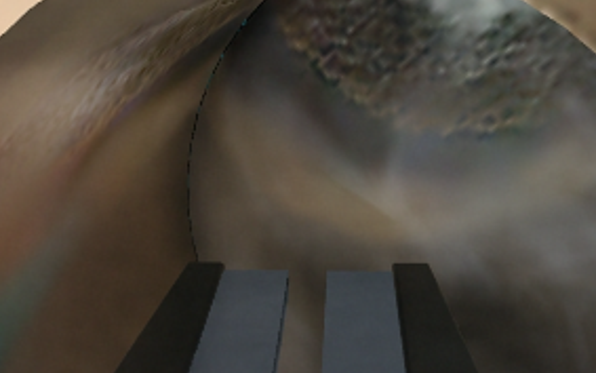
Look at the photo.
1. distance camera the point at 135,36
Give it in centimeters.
About 12.2 centimeters.
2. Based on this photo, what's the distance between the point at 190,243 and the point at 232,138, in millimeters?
About 21 millimeters.
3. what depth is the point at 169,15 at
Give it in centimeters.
About 12.4 centimeters.
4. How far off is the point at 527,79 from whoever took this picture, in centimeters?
About 13.6 centimeters.
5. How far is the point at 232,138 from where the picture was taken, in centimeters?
About 15.1 centimeters.
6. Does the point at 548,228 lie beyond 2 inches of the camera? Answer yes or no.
Yes.
